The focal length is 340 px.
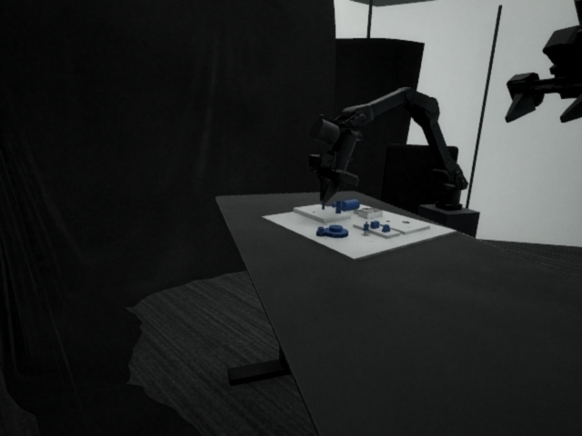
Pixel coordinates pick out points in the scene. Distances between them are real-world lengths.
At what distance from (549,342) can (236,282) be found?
1.947 metres

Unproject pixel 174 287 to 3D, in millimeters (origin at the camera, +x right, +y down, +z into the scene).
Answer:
(-746, 444, 2143)

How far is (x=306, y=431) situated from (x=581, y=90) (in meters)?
1.195

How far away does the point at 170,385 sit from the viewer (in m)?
1.341

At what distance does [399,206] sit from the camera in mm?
2229

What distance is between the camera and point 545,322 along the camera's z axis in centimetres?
48.9

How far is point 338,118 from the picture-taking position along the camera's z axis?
963 millimetres

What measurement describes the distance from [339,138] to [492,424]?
0.746 m

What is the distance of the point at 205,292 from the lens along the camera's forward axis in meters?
2.094

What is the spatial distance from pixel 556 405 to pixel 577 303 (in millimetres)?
287

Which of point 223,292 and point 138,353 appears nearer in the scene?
point 138,353

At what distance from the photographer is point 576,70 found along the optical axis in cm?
52.6

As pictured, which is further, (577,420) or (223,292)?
(223,292)

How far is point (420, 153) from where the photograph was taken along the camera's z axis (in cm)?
215.0

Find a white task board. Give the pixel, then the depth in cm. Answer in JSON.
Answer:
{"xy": [303, 224], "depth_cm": 92.1}

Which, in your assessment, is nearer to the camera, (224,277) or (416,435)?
(416,435)

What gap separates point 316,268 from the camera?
0.654m

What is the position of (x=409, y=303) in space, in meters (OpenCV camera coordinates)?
(0.187, 0.136, 0.530)
